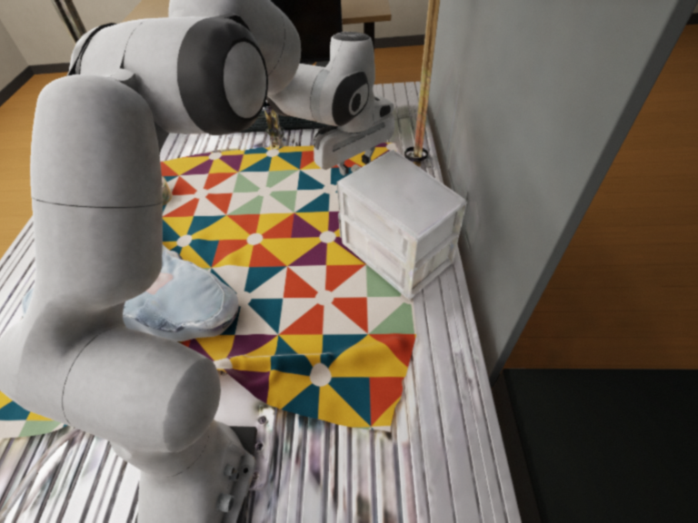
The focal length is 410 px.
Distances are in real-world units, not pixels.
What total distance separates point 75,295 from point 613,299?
1974mm

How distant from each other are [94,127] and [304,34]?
1259mm

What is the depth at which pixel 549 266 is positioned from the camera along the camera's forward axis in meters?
0.644

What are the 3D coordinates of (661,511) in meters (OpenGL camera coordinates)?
(0.501, -0.405, -0.706)

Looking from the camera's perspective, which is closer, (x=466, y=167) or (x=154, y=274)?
(x=154, y=274)

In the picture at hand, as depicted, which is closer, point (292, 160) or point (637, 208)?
point (292, 160)

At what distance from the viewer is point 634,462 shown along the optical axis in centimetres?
75.4

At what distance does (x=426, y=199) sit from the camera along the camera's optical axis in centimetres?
83.7

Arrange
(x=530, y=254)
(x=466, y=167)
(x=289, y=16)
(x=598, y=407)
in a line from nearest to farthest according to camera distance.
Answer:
(x=530, y=254)
(x=598, y=407)
(x=466, y=167)
(x=289, y=16)

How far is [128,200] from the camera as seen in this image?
1.139 ft

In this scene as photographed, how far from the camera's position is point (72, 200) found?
0.325 meters

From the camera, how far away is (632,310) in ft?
5.771

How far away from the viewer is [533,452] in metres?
0.767

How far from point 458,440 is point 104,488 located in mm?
618

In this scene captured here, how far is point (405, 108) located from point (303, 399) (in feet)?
3.514

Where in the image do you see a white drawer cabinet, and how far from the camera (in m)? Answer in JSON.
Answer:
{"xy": [418, 236], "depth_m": 0.771}

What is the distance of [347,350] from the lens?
0.818 meters

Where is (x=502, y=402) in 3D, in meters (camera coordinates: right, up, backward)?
(0.314, -0.293, -0.883)
